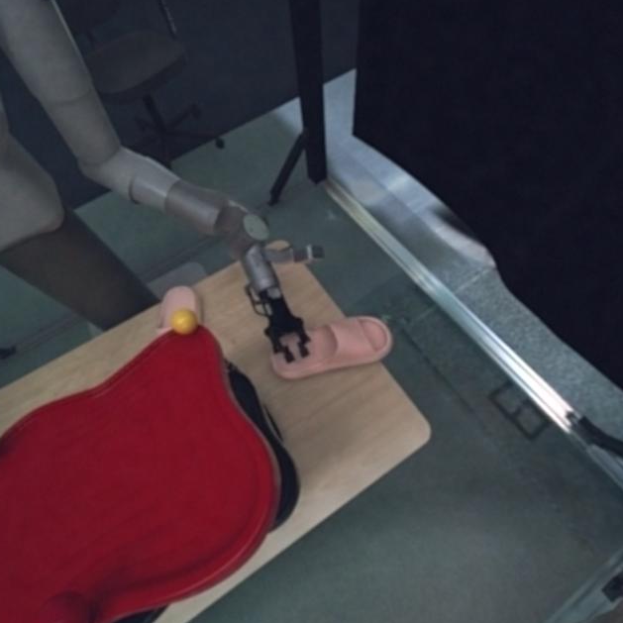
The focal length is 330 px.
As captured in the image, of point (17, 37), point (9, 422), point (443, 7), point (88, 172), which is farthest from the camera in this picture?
point (443, 7)

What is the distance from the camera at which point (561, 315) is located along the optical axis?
118.3cm

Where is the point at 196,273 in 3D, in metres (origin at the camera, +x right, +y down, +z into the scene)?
(-0.452, -0.147, 1.282)

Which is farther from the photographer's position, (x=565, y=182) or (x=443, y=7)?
(x=443, y=7)

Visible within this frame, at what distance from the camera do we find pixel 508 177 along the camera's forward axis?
1278 millimetres

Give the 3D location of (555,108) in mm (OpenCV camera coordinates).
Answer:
(762, -635, 1033)

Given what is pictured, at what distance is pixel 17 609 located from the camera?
9.18 inches

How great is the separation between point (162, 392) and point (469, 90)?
148.7 centimetres

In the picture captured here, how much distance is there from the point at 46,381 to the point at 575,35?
1.618 metres

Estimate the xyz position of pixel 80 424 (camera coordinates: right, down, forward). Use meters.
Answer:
(-0.255, 0.125, 0.359)

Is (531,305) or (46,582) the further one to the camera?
(531,305)

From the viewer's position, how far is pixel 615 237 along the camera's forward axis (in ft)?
3.000

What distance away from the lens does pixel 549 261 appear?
112.3 centimetres

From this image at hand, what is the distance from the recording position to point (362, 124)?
1802 millimetres

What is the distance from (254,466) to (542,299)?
4.378 feet

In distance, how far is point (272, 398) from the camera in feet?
2.250

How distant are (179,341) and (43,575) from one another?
23.9cm

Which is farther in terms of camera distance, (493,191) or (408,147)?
(408,147)

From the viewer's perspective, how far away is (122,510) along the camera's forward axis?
0.863 feet

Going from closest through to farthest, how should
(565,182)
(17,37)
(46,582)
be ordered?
(46,582) < (17,37) < (565,182)

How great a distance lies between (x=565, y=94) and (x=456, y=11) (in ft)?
1.555

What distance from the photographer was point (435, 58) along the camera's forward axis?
128.4 centimetres

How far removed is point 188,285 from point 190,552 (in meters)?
1.141
